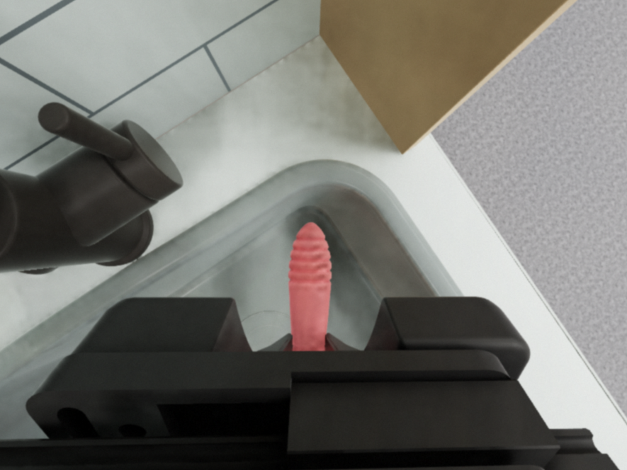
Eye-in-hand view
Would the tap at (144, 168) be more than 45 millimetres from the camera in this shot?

yes

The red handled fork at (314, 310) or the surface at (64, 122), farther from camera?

red handled fork at (314, 310)

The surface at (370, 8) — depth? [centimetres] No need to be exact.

10

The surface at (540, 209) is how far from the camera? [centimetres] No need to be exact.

79

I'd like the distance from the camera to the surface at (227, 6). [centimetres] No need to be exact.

10

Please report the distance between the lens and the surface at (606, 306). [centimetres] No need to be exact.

79

